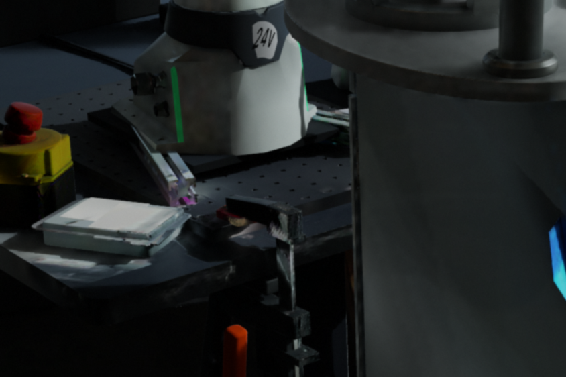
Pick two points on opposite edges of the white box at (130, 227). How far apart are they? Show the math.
Actual size: about 12.7 cm
Edge pixels: (44, 217), (179, 234)
Apparent size = sqrt((179 - 44)^2 + (234 - 217)^2) = 136 px
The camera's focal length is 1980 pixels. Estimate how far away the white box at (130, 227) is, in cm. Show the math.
Distance = focal length * actual size / apparent size = 1980 * 12.7 / 136 = 184.9 cm
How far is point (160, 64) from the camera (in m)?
1.945
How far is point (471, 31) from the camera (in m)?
1.186
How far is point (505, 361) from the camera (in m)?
1.230
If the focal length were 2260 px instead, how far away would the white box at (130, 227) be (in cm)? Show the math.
Distance = focal length * actual size / apparent size = 2260 * 12.7 / 136 = 211.0 cm
